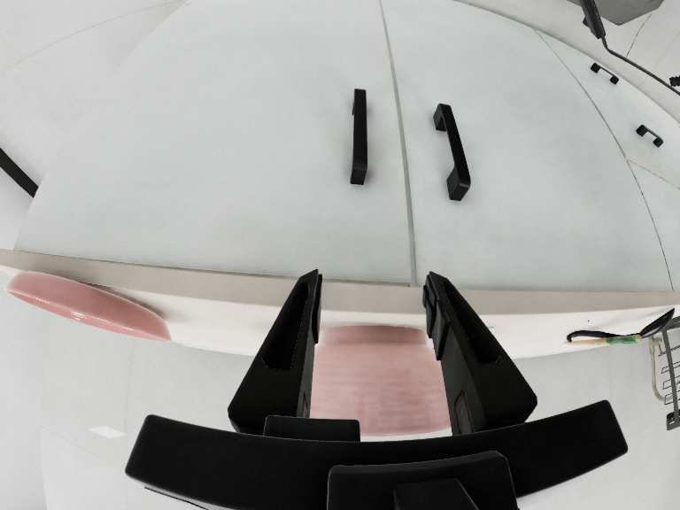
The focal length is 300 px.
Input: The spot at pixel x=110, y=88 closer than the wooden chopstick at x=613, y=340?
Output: No.
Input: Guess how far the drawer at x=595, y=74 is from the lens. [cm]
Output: 43.1
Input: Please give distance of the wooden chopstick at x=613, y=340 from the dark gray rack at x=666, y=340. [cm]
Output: 33.6
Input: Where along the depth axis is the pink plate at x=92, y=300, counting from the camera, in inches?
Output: 5.9
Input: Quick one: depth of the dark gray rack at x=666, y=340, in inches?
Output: 12.1
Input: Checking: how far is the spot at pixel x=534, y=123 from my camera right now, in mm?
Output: 292
